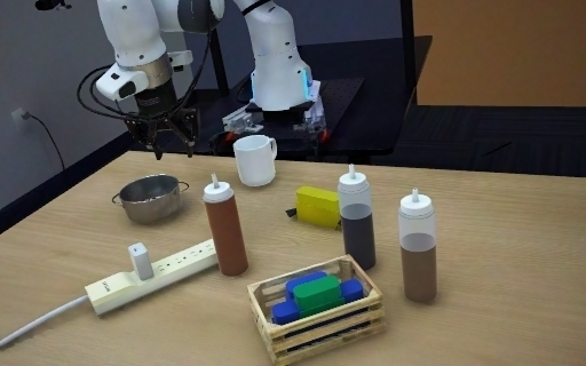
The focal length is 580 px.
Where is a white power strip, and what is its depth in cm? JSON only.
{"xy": [113, 285], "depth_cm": 90.7}
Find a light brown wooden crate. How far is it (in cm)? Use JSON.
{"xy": [275, 332], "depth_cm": 72.2}
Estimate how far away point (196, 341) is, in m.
0.81
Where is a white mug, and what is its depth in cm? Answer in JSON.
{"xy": [262, 169], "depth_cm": 120.5}
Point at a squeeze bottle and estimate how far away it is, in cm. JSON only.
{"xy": [229, 240], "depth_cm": 91.1}
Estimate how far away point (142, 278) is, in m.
0.92
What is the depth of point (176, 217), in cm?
115.4
